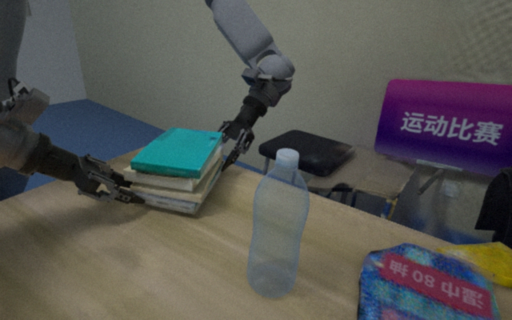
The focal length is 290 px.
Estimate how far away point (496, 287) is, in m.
0.459
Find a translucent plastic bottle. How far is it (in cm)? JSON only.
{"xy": [286, 193], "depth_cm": 33.8}
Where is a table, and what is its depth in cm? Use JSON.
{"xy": [386, 179], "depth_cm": 134.7}
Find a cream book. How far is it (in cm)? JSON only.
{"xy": [146, 189], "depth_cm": 54.9}
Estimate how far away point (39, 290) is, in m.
0.393
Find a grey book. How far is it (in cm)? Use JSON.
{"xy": [178, 206], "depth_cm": 54.4}
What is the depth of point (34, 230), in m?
0.492
